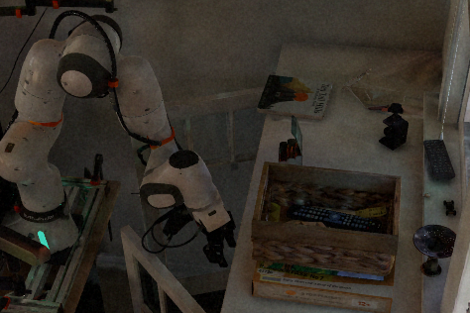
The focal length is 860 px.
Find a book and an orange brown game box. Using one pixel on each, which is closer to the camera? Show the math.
Book: pixel (301, 101), depth: about 235.3 cm
Orange brown game box: pixel (339, 304), depth: about 183.6 cm
Comparison: 183.6 < 235.3
Answer: orange brown game box
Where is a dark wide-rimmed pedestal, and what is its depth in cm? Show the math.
Pixel: (435, 253)
Edge pixels: (425, 275), (437, 224)
Span in pixels = sqrt((437 - 425)^2 + (275 - 224)^2) = 52 px
Actual span: about 11.0 cm
Distance = focal length * actual span / span in pixels = 860 * 11.0 / 52 = 181.9 cm
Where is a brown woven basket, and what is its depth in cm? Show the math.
Pixel: (320, 254)
Edge pixels: (254, 211), (399, 227)
Span in pixels = sqrt((399 - 254)^2 + (227 - 211)^2) = 146 px
Actual span: about 30.0 cm
Distance = focal length * actual span / span in pixels = 860 * 30.0 / 146 = 176.7 cm
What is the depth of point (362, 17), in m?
2.490
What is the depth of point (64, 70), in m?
1.792
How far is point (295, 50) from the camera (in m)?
2.560
